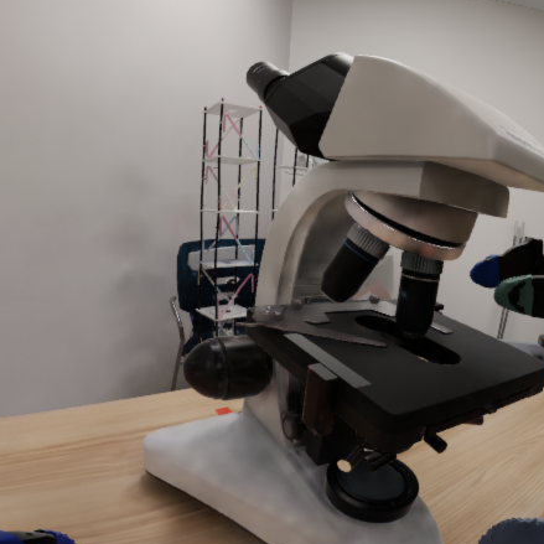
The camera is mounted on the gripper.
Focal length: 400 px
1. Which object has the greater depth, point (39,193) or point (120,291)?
Point (120,291)
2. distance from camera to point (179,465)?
30.5 centimeters
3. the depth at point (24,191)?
86.4 centimeters
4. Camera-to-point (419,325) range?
20.7 centimeters
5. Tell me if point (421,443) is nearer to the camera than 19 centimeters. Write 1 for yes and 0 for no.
0
